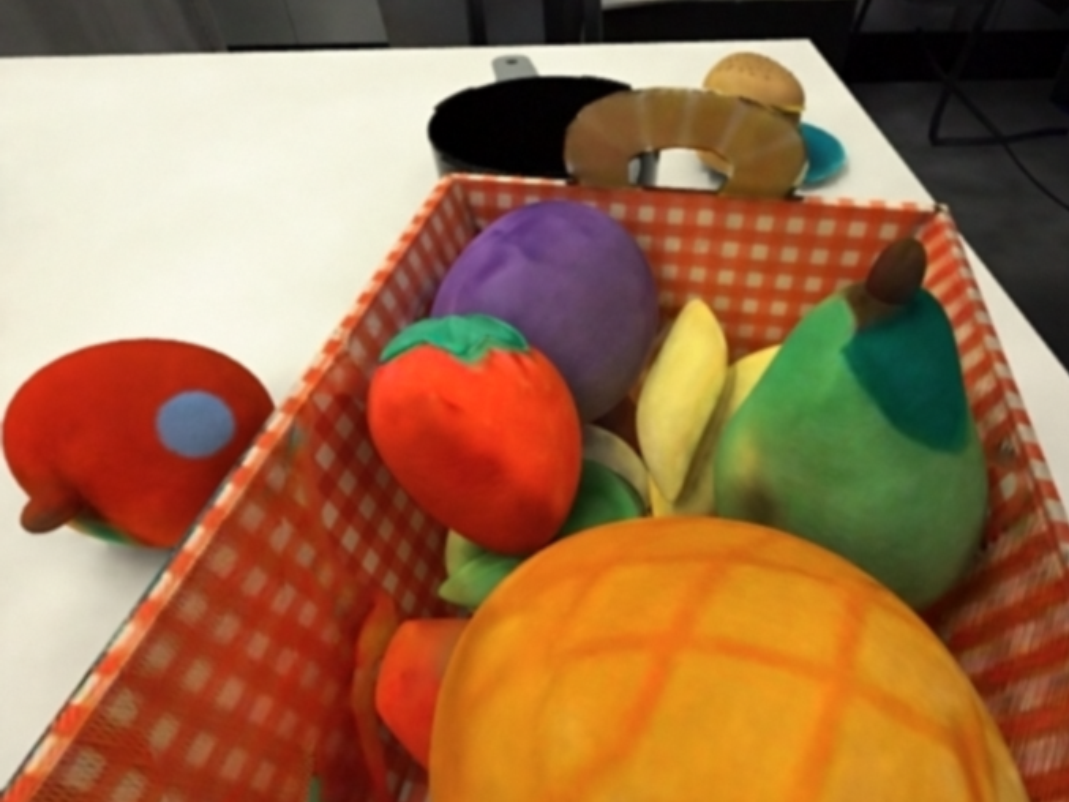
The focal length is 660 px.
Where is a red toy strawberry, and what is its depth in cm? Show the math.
Pixel: (496, 401)
Edge pixels: (391, 339), (566, 514)
Size in the image = sqrt((566 - 391)^2 + (514 - 339)^2) = 247 px
Real size ≈ 6.1 cm
Depth = focal length * real size / size in the image = 660 * 6.1 / 247 = 16.3 cm
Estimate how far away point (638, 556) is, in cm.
10.3
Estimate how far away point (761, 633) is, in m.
0.084
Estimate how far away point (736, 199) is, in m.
0.234
